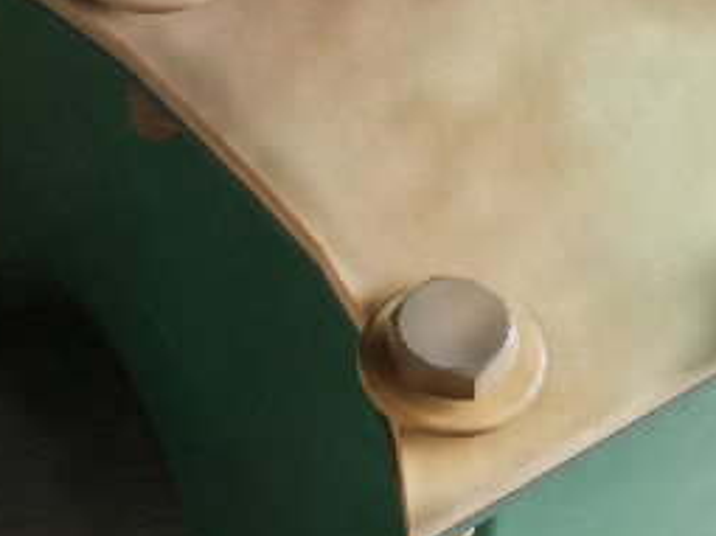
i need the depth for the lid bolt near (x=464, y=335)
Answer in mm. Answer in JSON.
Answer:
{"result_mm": 524}
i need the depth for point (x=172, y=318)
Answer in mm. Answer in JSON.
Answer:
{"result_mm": 695}
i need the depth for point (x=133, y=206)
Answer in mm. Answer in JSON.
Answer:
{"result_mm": 688}
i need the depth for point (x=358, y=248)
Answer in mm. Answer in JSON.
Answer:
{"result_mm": 543}
